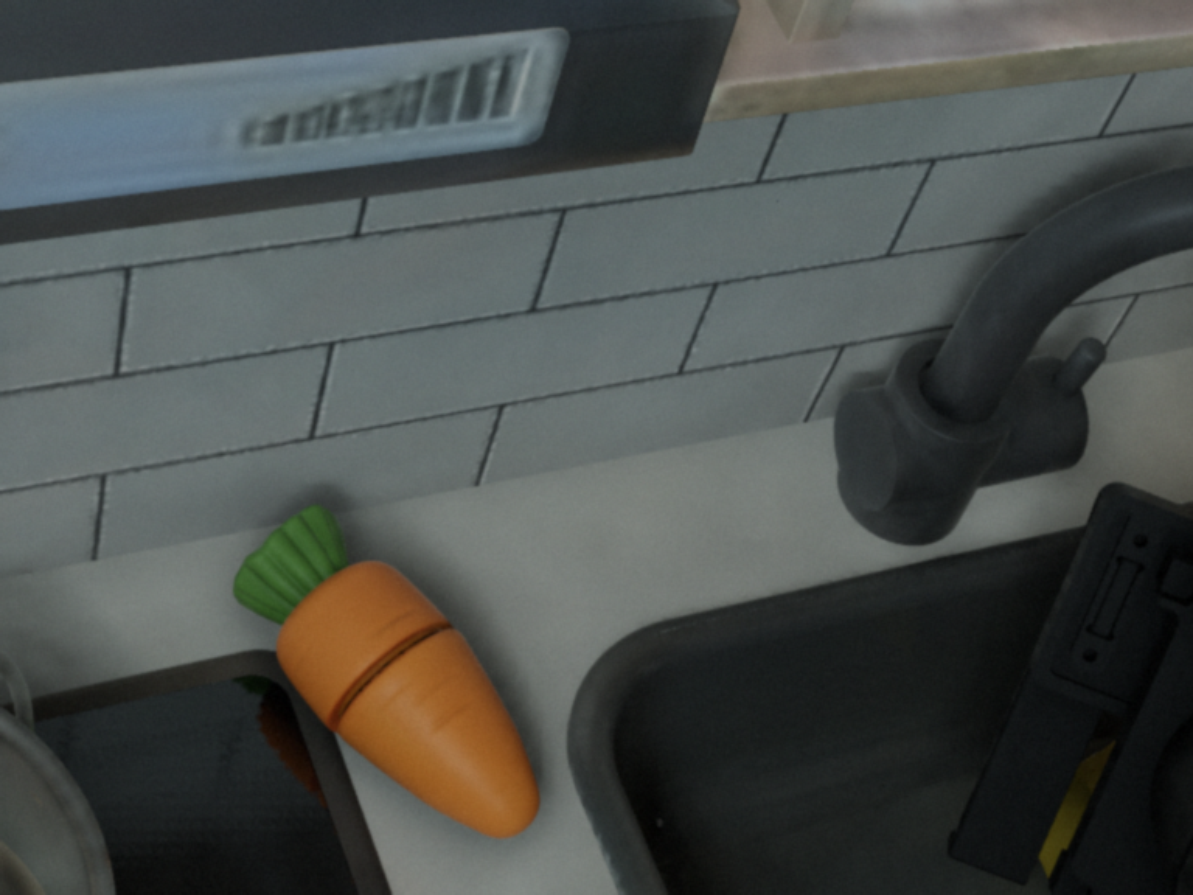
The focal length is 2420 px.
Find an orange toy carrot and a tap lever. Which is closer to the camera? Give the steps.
Orange toy carrot: at (431, 686), depth ≈ 55.2 cm
Tap lever: at (1066, 404), depth ≈ 65.1 cm
Compare the depths: 55.2 < 65.1
Answer: orange toy carrot
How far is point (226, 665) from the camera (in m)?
0.576
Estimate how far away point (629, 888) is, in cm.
57.0
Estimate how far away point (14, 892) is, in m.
0.525
